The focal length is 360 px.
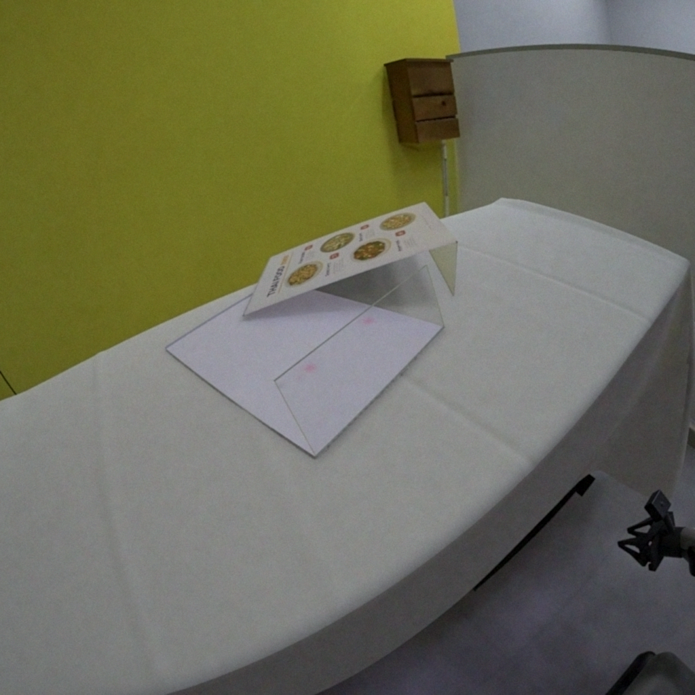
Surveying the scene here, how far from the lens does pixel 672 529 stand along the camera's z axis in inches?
14.40

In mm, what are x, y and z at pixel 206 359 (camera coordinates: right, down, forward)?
(-169, 14, 405)

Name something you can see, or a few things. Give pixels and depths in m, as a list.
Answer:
- white thai food menu stand (374,251): 0.465 m
- brown wooden wall box (417,106): 1.087 m

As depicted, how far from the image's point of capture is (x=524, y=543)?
0.779 metres

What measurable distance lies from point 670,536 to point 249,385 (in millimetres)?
708

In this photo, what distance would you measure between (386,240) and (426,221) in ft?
0.230

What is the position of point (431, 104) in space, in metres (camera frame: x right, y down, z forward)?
(0.318, -0.924, 1.106)

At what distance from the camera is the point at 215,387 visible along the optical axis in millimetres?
361

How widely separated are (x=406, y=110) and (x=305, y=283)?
107.5 cm

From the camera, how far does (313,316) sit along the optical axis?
448 mm

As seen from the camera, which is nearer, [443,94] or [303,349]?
[303,349]

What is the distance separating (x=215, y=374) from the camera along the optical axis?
377 mm

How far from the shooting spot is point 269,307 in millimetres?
488

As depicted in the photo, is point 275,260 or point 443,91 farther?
point 443,91

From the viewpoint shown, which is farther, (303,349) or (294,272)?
(294,272)

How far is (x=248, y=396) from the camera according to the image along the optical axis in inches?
13.45

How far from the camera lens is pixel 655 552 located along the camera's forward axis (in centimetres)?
37.3

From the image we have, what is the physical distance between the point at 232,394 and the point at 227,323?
15.5 centimetres
